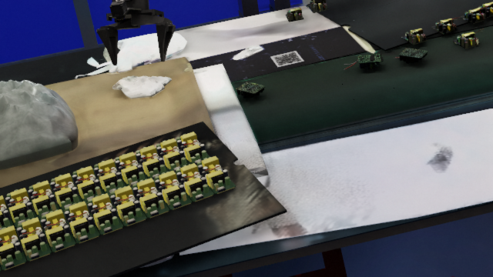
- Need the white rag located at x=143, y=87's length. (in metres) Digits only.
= 0.11
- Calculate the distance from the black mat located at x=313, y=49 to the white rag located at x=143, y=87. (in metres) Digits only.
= 0.37
